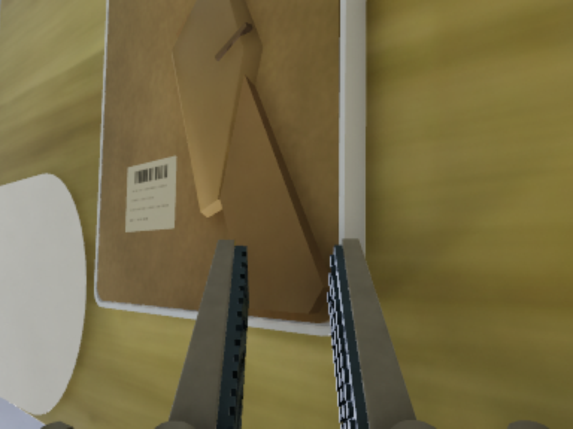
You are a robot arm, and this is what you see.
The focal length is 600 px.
distance camera to the point at (x=273, y=323) (cm) = 19.3
the white arched board at (x=26, y=355) z distance from camera (cm) = 38.2
the point at (x=157, y=262) depth from viewpoint (cm) = 25.1
proximity winner the point at (x=361, y=225) vs the point at (x=191, y=416) = point at (x=191, y=416)
distance camera to the point at (x=214, y=396) (cm) = 10.9
sensor-to-point at (x=141, y=3) distance (cm) = 27.9
camera range to the point at (x=324, y=204) (cm) = 18.1
real distance the white arched board at (x=26, y=355) to the point at (x=324, y=204) (cm) = 28.4
